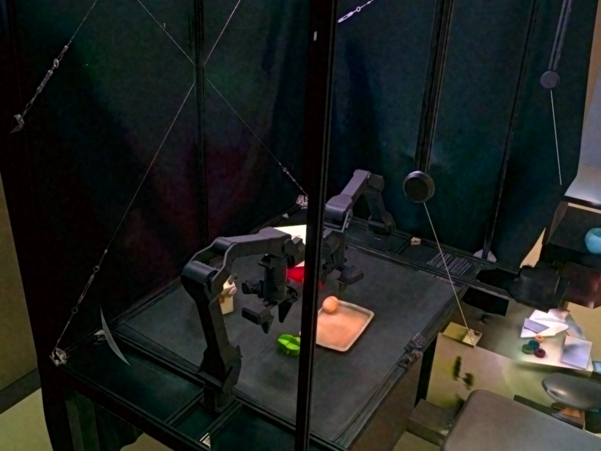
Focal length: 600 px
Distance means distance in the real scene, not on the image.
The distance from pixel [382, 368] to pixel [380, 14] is 1.15 m.
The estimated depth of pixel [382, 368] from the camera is 1.59 m.
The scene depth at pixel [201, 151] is 1.81 m.
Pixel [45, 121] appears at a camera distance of 1.34 m.
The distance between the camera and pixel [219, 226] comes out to 2.02 m.
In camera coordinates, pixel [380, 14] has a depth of 2.00 m.
